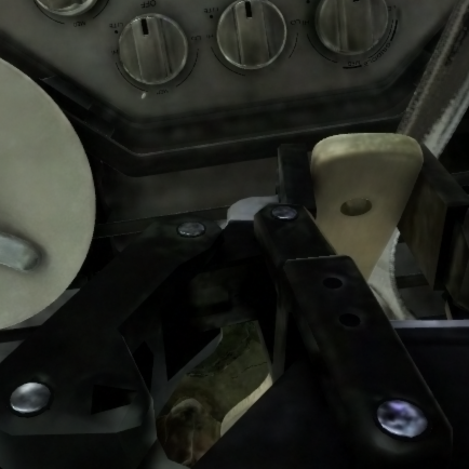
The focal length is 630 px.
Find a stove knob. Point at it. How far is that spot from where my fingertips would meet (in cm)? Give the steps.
Where the fingertips would meet: pixel (348, 174), depth ≈ 17.0 cm
Stove knob: pixel (356, 2), depth ≈ 36.2 cm
Ahead = object depth - fingertip depth = 36.2 - 17.0 = 19.2 cm
Right of the fingertips ≈ 4.7 cm
Down from the fingertips ≈ -11.0 cm
Total distance = sqrt(ahead^2 + right^2 + down^2) = sqrt(19.2^2 + 4.7^2 + (-11.0)^2) = 22.6 cm
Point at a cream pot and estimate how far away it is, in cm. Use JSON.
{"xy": [450, 68], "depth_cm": 26.2}
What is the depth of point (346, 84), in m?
0.414
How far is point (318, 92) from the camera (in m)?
0.416
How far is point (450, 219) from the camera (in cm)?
13.3
